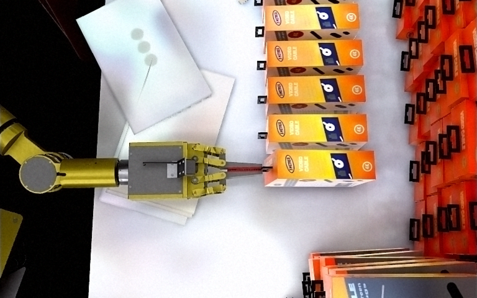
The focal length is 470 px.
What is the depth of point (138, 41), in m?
0.895
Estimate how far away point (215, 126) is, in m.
0.859
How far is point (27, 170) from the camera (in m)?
0.761
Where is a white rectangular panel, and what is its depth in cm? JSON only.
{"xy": [163, 82], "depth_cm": 87.5}
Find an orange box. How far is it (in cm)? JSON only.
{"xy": [337, 167], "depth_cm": 73.8}
